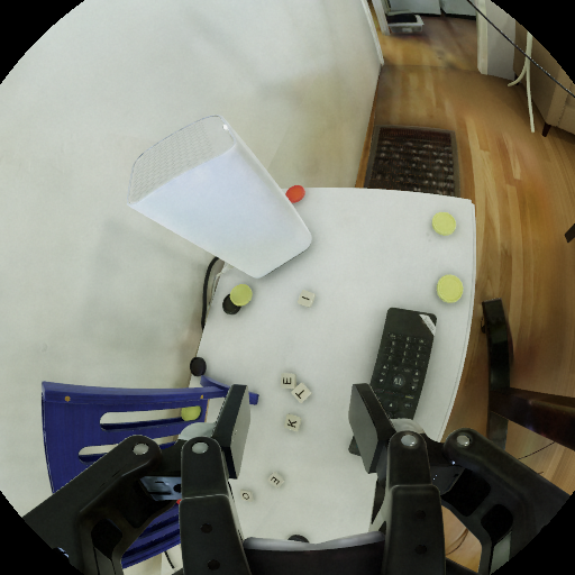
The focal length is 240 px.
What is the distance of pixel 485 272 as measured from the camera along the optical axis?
0.703 metres

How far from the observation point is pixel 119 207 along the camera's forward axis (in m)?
0.245

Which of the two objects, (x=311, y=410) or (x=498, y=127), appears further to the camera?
(x=498, y=127)

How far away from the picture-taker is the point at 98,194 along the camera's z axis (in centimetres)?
21.5

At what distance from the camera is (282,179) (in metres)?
0.543

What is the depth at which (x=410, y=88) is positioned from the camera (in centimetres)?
109.1

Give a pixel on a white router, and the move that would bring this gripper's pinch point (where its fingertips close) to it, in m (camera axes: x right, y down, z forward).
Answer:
(208, 194), offset (-0.070, -0.129, 0.076)

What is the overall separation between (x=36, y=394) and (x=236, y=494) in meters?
0.310

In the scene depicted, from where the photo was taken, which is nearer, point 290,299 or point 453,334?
point 453,334

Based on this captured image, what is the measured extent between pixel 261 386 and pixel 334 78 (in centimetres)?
99.7

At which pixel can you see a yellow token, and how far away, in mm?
(449,289), 228 mm

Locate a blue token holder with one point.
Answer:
(83,429)

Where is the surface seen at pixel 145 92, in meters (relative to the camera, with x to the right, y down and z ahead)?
(-0.193, -0.264, 0.212)

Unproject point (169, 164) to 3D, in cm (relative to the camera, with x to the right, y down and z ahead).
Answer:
(-10.0, -10.3, 16.9)

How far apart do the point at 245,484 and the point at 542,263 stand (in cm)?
119.7

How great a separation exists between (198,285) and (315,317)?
218 millimetres

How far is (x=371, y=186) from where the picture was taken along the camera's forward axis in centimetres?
101.1

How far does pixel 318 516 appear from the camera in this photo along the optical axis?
0.210m

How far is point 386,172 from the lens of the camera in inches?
39.19

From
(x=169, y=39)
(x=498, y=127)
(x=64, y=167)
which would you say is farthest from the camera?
(x=498, y=127)
